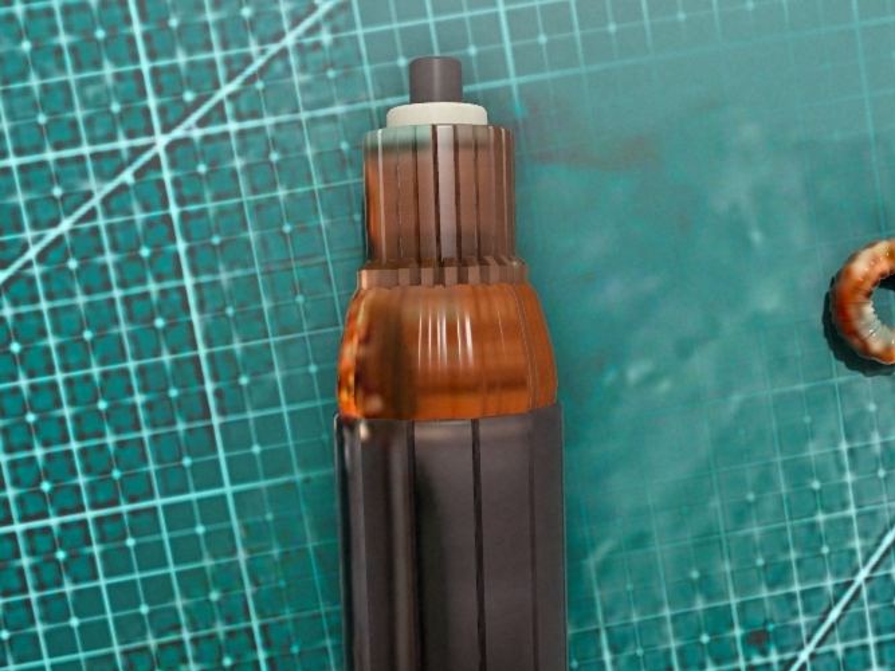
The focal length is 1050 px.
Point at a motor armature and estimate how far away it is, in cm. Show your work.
Location: (439, 597)
Edge pixels: (332, 417), (563, 413)
Apparent span = sqrt((563 - 332)**2 + (417 - 413)**2) = 231 px
Actual span ~ 2.8 cm
Distance = focal length * actual span / apparent span = 1050 * 2.8 / 231 = 12.7 cm
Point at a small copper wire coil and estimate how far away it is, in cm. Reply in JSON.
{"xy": [874, 265], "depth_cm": 14.4}
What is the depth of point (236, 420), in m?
0.148
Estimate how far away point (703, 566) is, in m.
0.154
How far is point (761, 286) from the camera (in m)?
0.151
